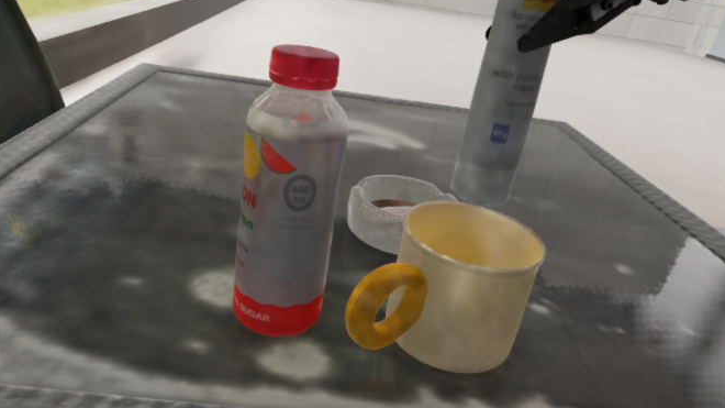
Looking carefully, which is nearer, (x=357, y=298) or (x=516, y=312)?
(x=357, y=298)

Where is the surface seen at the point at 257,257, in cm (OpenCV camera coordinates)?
(-6.3, 3.2, 32.8)

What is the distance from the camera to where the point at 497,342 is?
34.4cm

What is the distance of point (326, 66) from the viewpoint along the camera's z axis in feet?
0.961

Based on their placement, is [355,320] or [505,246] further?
[505,246]

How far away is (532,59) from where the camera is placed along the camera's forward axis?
0.278 m

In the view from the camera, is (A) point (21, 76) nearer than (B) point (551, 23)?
No

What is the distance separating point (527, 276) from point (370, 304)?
98 mm

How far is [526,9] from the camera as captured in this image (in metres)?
0.268

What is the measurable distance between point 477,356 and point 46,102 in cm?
81.5

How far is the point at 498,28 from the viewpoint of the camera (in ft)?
0.893

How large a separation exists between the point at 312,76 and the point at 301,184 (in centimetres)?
5.9

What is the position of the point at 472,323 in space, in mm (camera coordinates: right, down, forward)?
(66, 72, 332)

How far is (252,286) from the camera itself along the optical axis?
337mm

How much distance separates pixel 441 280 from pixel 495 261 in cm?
8.7

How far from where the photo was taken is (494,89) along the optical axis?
282mm

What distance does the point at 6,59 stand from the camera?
78.6 centimetres
